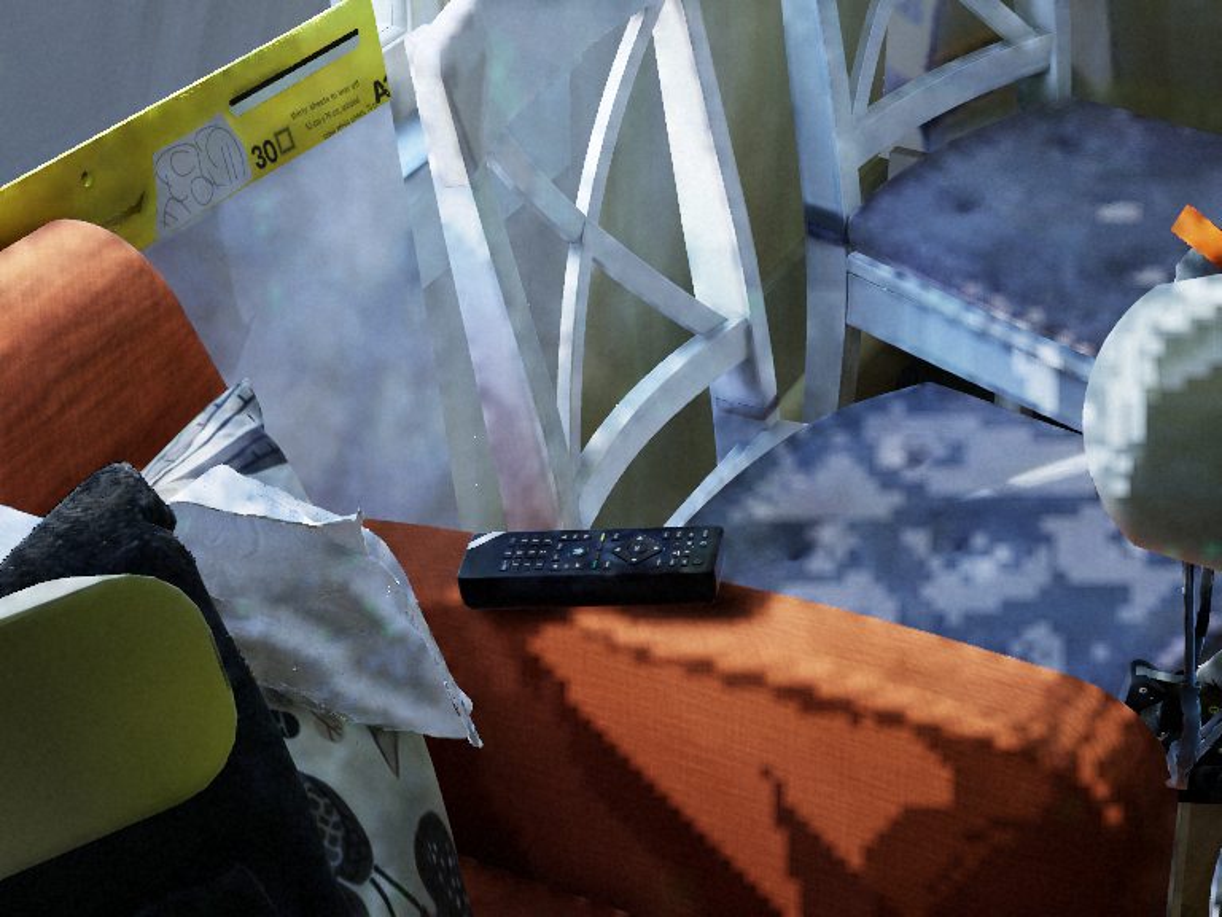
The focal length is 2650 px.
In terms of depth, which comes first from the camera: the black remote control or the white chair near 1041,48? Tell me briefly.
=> The black remote control, by the look of it.
